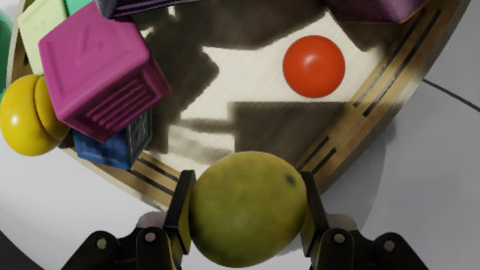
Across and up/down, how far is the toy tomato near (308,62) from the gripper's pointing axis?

right by 0.038 m / up by 0.053 m

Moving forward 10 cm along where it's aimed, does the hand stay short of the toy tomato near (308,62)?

no

